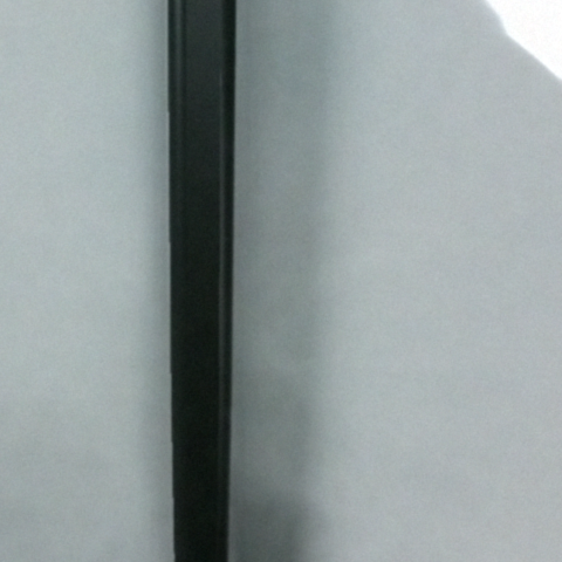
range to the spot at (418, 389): 117 mm
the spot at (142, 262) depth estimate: 111 mm
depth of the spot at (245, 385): 115 mm
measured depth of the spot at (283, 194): 110 mm
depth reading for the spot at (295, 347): 114 mm
